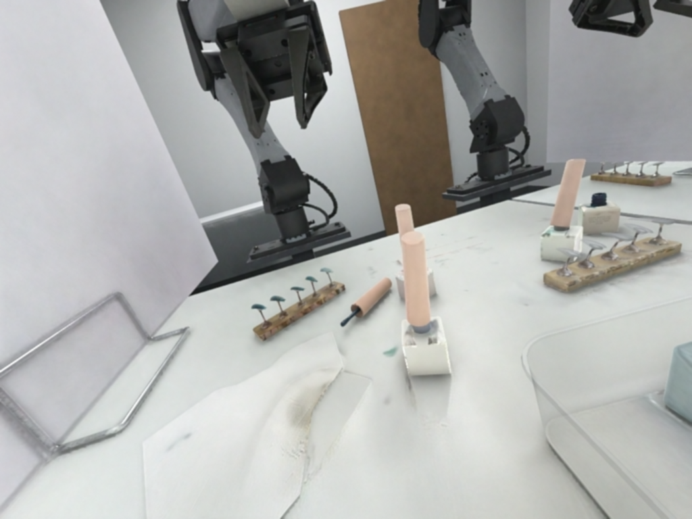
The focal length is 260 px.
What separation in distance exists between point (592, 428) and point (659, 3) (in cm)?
48.0

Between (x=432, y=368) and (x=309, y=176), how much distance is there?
0.462m

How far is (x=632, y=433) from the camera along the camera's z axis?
0.384ft

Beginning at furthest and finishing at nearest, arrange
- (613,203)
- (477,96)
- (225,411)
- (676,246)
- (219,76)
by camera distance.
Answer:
1. (477,96)
2. (219,76)
3. (613,203)
4. (676,246)
5. (225,411)

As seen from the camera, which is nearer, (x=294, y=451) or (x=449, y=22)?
(x=294, y=451)

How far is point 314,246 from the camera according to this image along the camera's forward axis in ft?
1.703

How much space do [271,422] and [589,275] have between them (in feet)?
0.882

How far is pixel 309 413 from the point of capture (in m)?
0.172

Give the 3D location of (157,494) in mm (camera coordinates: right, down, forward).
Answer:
(-107, 133, 148)

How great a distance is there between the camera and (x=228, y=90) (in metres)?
0.476

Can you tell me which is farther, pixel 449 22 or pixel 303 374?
pixel 449 22

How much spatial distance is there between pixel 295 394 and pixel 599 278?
26.1 centimetres

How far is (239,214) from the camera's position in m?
1.960

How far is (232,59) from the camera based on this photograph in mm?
237

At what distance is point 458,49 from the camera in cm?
54.0

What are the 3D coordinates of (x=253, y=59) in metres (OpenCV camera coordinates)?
(-0.089, -0.192, 0.252)

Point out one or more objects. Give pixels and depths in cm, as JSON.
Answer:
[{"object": "white paper tissue", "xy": [266, 436], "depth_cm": 16.0}, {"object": "peach handled nail polish brush", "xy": [371, 299], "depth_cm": 26.4}, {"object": "white square nail polish bottle", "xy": [604, 215], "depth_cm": 28.1}, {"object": "wooden strip", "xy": [328, 290], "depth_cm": 31.8}]

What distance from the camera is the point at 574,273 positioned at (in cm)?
22.2
